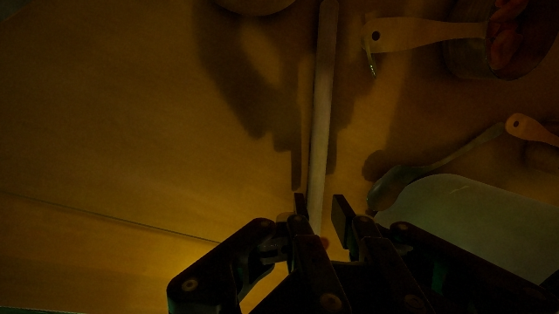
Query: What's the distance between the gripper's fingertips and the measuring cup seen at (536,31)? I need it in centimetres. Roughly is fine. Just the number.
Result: 21
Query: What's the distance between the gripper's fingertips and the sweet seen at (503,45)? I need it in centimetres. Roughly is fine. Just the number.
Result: 19
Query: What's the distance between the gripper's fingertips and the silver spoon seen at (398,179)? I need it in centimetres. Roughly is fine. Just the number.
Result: 9
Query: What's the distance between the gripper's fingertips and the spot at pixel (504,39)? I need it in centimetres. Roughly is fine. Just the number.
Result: 19
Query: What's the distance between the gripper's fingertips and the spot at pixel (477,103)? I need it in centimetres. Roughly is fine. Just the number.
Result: 18
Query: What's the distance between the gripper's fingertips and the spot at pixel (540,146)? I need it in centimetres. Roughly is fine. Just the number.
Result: 25
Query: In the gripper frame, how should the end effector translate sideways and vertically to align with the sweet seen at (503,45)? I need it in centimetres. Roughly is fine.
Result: right: 14 / up: 12
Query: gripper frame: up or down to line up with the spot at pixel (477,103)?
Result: up
